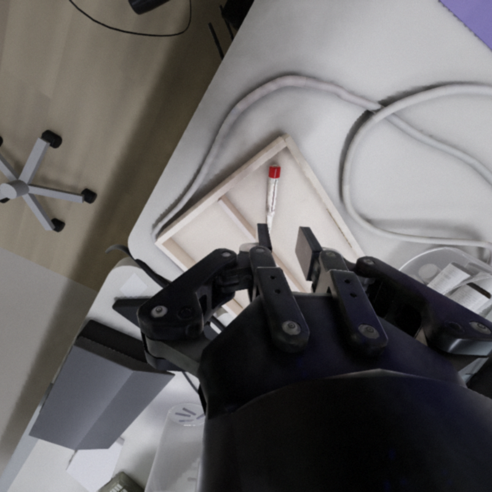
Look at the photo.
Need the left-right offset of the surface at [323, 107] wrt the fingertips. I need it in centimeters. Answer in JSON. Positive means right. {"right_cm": 4.7}
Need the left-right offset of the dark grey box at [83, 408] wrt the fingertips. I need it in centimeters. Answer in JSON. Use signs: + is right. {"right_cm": -28.5}
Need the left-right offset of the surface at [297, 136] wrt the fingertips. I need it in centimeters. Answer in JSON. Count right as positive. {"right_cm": 2.5}
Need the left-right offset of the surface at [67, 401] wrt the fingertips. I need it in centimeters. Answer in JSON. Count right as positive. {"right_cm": -30.7}
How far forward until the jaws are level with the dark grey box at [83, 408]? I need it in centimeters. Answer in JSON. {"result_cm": 5.1}
